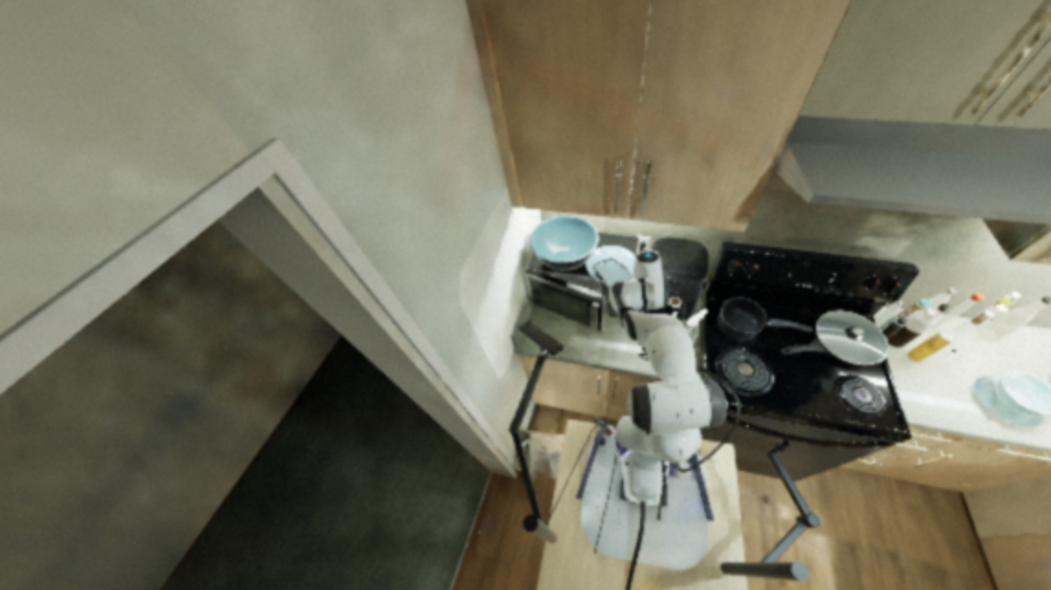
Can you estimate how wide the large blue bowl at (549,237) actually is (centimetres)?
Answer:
Around 30 cm, I'd say.
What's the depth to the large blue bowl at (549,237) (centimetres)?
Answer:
161 cm.
